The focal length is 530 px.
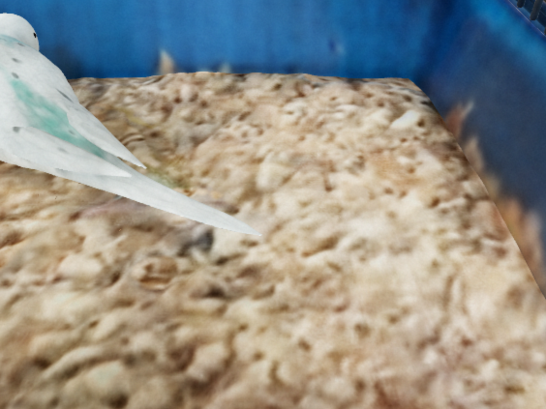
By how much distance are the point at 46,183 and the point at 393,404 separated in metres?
0.183

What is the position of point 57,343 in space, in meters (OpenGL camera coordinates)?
(-0.075, -0.048, -0.186)

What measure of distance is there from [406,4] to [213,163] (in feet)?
0.517

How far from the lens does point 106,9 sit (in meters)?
0.309

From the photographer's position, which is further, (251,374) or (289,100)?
(289,100)

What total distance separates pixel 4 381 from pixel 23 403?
0.013 m

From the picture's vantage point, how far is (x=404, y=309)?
7.90 inches

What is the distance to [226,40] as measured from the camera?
12.80 inches

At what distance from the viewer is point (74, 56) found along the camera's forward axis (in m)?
0.325

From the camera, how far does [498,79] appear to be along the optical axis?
0.814 feet

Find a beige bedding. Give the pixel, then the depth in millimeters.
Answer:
[56,389], 173 millimeters

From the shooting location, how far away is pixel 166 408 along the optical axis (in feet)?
0.558

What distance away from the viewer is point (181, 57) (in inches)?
12.99

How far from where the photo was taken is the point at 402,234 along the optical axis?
0.756ft

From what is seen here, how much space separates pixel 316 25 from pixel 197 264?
180mm

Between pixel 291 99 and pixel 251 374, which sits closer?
pixel 251 374

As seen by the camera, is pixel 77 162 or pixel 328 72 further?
pixel 328 72

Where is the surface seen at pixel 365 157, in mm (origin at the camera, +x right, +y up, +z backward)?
(48, 25, -276)
